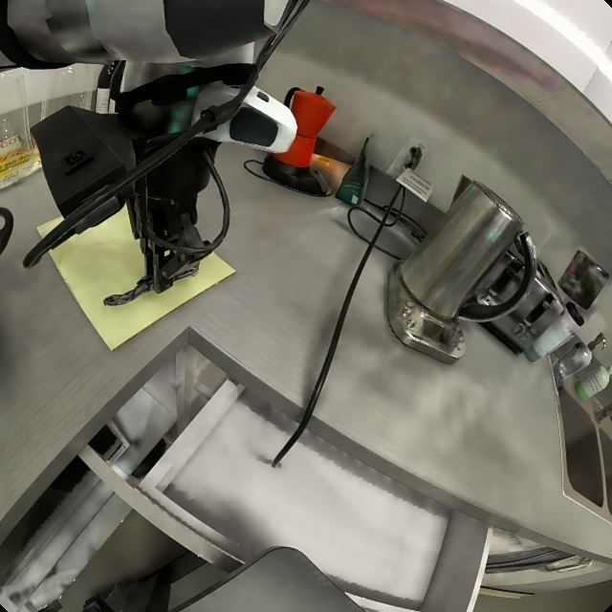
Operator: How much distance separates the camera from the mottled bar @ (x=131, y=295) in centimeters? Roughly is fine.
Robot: about 26 centimeters
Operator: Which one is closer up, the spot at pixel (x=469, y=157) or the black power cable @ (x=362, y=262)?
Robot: the black power cable @ (x=362, y=262)
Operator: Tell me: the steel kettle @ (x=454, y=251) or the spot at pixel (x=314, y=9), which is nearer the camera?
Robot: the steel kettle @ (x=454, y=251)
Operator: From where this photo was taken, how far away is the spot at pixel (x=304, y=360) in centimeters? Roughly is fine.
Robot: about 37 centimeters
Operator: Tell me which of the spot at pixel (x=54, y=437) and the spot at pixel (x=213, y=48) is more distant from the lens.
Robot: the spot at pixel (x=54, y=437)
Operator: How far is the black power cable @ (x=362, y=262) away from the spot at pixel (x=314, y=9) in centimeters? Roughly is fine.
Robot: about 75 centimeters
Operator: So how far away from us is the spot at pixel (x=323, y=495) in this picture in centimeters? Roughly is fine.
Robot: about 42 centimeters
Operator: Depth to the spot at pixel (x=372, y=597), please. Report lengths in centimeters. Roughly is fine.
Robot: about 31 centimeters
